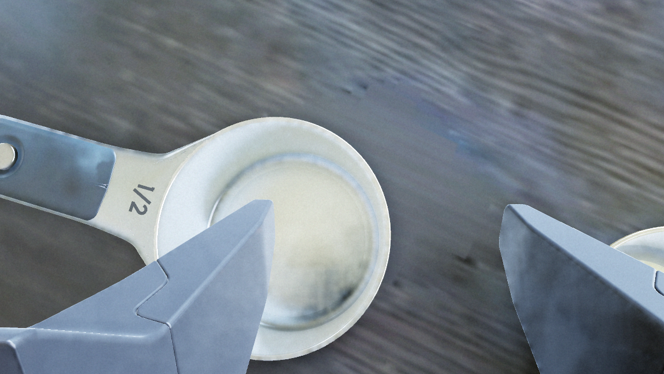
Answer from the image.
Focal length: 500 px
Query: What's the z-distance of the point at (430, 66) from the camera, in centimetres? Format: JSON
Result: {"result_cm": 19.1}
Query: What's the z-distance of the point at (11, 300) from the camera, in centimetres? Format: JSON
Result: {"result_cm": 19.4}
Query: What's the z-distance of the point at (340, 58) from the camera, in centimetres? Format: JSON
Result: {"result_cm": 19.5}
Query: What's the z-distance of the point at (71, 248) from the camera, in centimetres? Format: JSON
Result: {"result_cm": 19.5}
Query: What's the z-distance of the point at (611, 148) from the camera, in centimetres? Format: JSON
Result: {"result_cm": 17.9}
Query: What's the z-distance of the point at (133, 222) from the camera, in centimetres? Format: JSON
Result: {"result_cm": 15.7}
